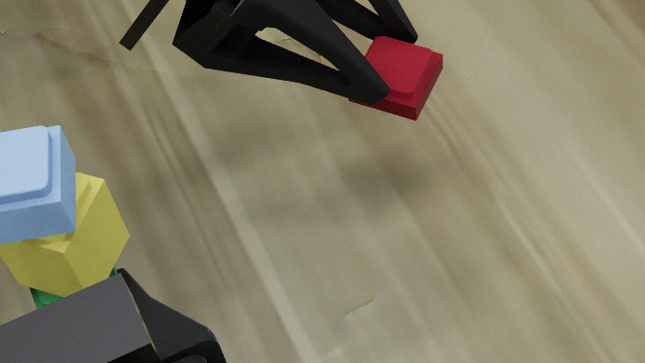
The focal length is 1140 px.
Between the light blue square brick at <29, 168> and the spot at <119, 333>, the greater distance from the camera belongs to the light blue square brick at <29, 168>.
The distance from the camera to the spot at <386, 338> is fifty-four centimetres.
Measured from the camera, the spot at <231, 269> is fifty-six centimetres away.
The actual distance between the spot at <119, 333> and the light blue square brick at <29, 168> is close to nine centimetres.
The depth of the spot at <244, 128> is sixty-two centimetres.
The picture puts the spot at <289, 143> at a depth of sixty-one centimetres.
